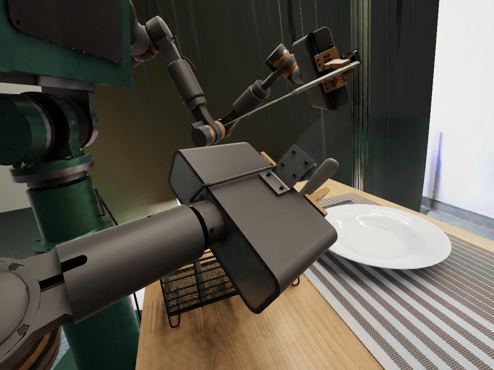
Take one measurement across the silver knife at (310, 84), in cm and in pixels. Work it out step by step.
Physical span ≈ 22.4 cm
Opposite edges: (221, 126), (359, 61)
Span in the image = √((359 − 221)² + (126 − 61)²) = 153 px
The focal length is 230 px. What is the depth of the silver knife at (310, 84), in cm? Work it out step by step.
Depth = focal length × physical span / span in the image = 230 × 22.4 / 153 = 33.7 cm
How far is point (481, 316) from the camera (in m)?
0.279
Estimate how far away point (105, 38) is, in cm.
43.0
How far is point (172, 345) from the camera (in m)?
0.290
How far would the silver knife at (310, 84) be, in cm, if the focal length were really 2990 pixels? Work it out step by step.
Depth = focal length × physical span / span in the image = 2990 × 22.4 / 153 = 437.8 cm
